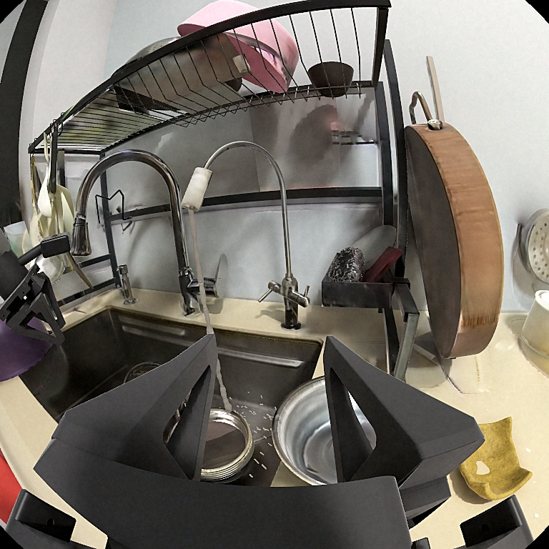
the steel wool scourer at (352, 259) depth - 0.356 m
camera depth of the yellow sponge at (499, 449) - 0.149 m
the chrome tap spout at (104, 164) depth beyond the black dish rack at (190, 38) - 0.179 m
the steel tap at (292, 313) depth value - 0.475 m
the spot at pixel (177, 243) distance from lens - 0.521 m
